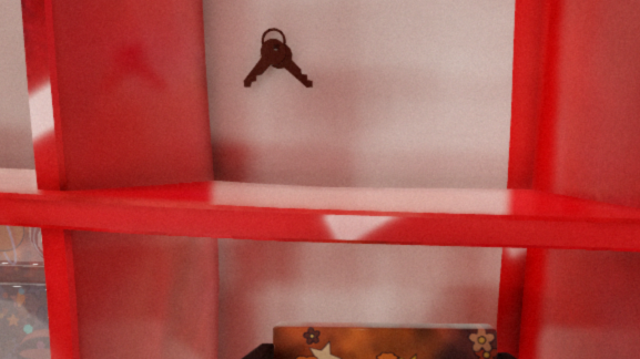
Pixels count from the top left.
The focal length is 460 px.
Find the real distance, not the image one, between the dark reddish-brown keys near x=275, y=58 and the spot at pixel x=365, y=64.
33 millimetres
Does the dark reddish-brown keys near x=275, y=58 lie farther from the camera than the spot at pixel x=119, y=166?
yes
If you stretched a string from the spot at pixel x=179, y=348 straight to the spot at pixel x=255, y=42, how long would it be?
109 millimetres
From this vantage point, how far off is the spot at pixel x=451, y=165?
168 millimetres
From where this photo was taken, how far away is the spot at pixel x=151, y=136?
135 millimetres
From where this photo was taken, how far away is the spot at pixel x=179, y=348?
148 millimetres
Range to the spot at pixel x=365, y=64?
170 millimetres
The spot at pixel x=451, y=165 to the spot at pixel x=200, y=208, how far?
110 millimetres
